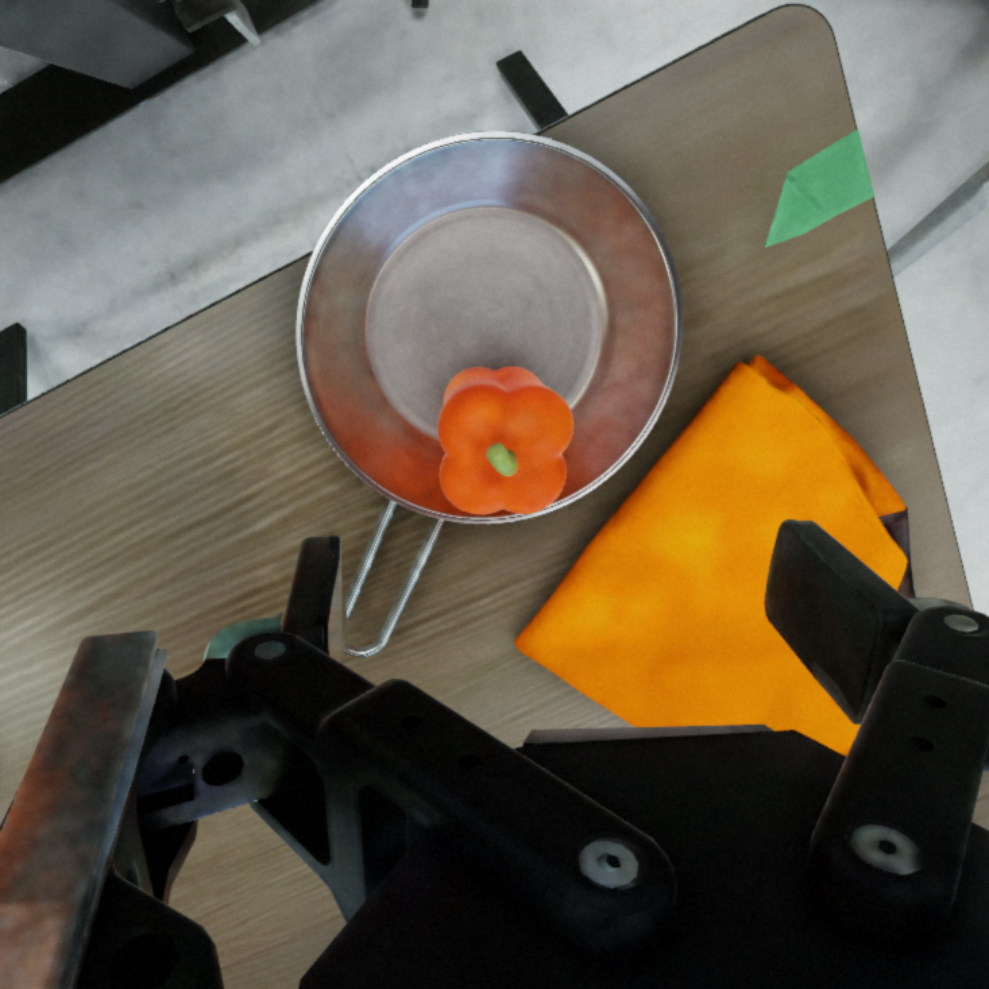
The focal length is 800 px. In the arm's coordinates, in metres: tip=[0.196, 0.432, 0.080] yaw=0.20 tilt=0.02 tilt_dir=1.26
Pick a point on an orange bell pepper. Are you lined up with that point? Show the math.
Orange bell pepper: pixel (479, 467)
Going straight down, the gripper lands at: (495, 424)
Error right in the picture ≈ -0.005 m
Error up in the picture ≈ -0.014 m
Picture right, in the arm's axes = (cos(yaw), sin(yaw)) = (cos(0.20), sin(0.20)) = (0.980, 0.199)
Picture up, in the arm's axes = (-sin(yaw), cos(yaw)) = (-0.199, 0.980)
Move = error right × picture right + error up × picture up = -0.005 × (0.980, 0.199) + (-0.014) × (-0.199, 0.980) = (-0.002, -0.015) m
Goal = tip + move = (0.196, 0.432) + (-0.002, -0.015) = (0.194, 0.417) m
Length of the move = √((-0.002)² + (-0.015)²) = 0.015 m
Lined up (within 0.02 m)? 0.015 < 0.02, so yes
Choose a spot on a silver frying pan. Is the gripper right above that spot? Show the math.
Silver frying pan: pixel (409, 282)
Going straight down, the gripper lands at: (495, 424)
Error right in the picture ≈ -0.025 m
Error up in the picture ≈ 0.038 m
Picture right, in the arm's axes = (cos(yaw), sin(yaw)) = (cos(0.20), sin(0.20)) = (0.980, 0.199)
Picture up, in the arm's axes = (-sin(yaw), cos(yaw)) = (-0.199, 0.980)
Move = error right × picture right + error up × picture up = -0.025 × (0.980, 0.199) + 0.038 × (-0.199, 0.980) = (-0.032, 0.032) m
Goal = tip + move = (0.196, 0.432) + (-0.032, 0.032) = (0.164, 0.464) m
Length of the move = √((-0.032)² + 0.032²) = 0.045 m
Lined up (within 0.02 m)? 0.045 ≥ 0.02, so no
